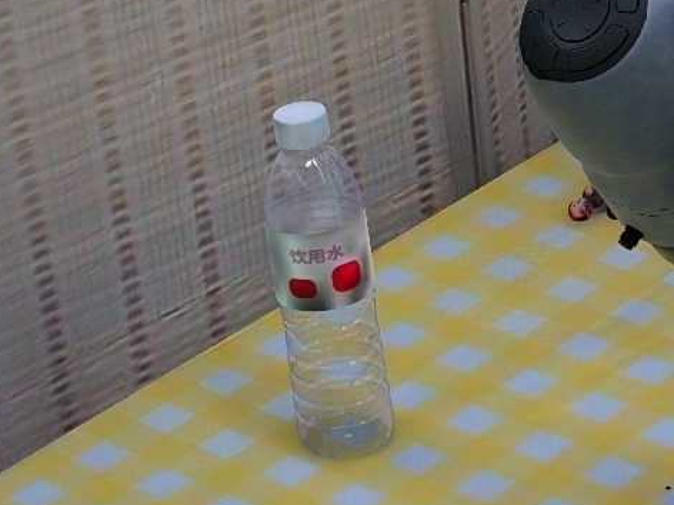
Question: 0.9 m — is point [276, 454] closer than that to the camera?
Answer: Nope

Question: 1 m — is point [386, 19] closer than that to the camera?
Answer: Nope

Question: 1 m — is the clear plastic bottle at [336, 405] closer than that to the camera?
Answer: Nope

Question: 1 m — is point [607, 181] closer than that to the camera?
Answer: Nope

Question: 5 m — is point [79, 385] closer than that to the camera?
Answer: Yep

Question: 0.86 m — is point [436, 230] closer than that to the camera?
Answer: Nope

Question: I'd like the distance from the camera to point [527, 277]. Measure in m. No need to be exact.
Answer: The depth is 2.0 m.

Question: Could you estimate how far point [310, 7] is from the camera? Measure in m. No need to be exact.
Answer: It's about 2.1 m away.

